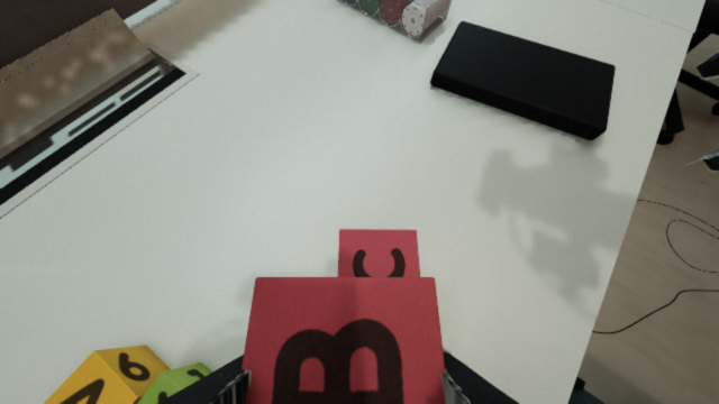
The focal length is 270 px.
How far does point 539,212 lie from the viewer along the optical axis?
28.6 centimetres

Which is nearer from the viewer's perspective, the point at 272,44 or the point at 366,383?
the point at 366,383

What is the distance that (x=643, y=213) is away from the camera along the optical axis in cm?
108.8

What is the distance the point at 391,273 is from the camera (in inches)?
6.31

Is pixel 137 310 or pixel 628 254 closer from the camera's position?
pixel 137 310

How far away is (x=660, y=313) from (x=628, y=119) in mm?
1053

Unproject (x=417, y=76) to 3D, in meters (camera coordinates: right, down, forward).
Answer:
(0.080, -0.173, 0.368)

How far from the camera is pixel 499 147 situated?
320mm

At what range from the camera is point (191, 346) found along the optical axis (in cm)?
23.3

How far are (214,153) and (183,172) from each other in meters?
0.039

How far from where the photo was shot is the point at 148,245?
0.886 ft

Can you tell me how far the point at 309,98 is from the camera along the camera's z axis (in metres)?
0.351

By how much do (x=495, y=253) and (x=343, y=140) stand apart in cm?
20.9

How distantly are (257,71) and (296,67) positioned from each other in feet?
0.174

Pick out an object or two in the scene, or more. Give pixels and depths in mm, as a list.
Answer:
- black case (540, 95): 321 mm

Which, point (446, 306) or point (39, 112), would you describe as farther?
point (39, 112)

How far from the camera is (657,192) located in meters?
1.127

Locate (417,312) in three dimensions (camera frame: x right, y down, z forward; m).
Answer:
(0.015, 0.029, 0.070)
